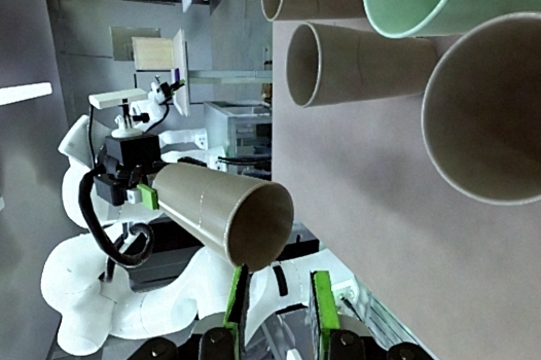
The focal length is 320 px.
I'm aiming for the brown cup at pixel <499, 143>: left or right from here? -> Right.
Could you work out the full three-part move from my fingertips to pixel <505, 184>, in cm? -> Right: 12.4 cm, then up: 4.3 cm, then forward: 3.7 cm.
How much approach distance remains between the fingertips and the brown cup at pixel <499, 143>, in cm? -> ~7.2 cm.
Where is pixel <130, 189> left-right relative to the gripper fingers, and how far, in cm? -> Left: 18.0 cm.
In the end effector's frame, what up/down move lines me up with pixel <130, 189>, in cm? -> Down: 3.4 cm.
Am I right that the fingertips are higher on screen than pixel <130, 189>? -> No.
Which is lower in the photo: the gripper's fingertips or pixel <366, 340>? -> Pixel <366, 340>.
